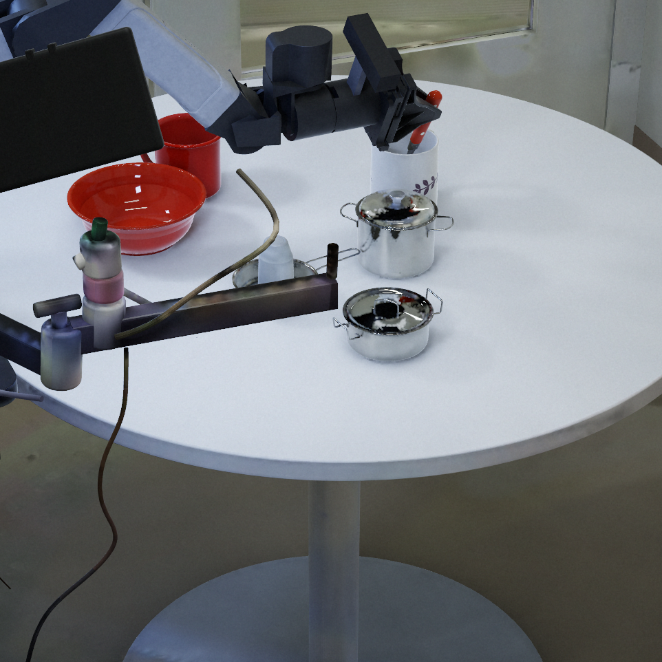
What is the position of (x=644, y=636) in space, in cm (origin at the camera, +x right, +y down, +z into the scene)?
(45.2, 44.1, 295.2)

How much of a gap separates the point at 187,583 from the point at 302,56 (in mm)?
1090

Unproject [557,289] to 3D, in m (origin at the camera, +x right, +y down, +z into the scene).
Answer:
(0.259, -0.048, 2.348)

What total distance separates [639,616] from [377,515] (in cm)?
44.9

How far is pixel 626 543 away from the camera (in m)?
3.136

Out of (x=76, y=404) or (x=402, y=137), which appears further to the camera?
(x=402, y=137)

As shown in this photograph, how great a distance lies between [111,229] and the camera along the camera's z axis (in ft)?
7.733

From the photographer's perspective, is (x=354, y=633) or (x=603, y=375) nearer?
(x=603, y=375)

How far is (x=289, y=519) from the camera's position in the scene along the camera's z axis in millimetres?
3185

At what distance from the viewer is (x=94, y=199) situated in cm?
246.0

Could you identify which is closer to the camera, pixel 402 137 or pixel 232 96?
pixel 232 96

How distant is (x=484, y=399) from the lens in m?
2.156

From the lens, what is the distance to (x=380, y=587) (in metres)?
3.013

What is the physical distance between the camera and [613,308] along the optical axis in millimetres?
2313

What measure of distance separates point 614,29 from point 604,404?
6.521 ft

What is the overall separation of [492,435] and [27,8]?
0.650 meters

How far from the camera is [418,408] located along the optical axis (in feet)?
7.024
